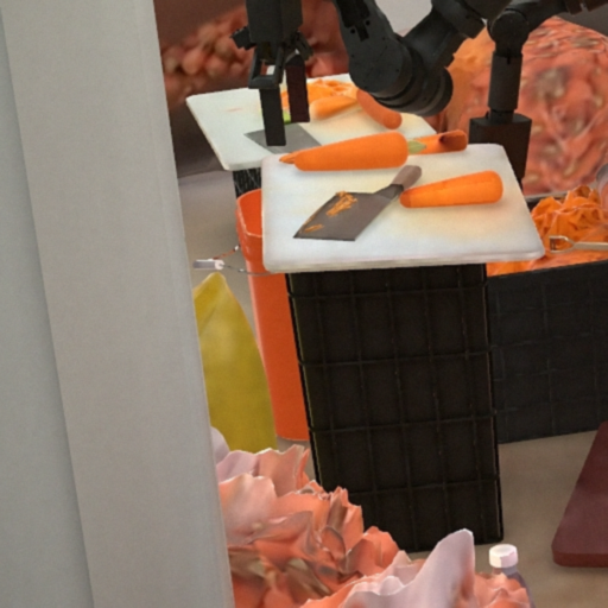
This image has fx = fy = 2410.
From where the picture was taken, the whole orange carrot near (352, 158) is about 3.47m away.
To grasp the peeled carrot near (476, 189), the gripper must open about 0.04m.
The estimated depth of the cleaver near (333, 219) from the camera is 3.24m.
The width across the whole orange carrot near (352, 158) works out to 0.05m.
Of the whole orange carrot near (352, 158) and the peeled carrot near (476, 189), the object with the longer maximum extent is the whole orange carrot.
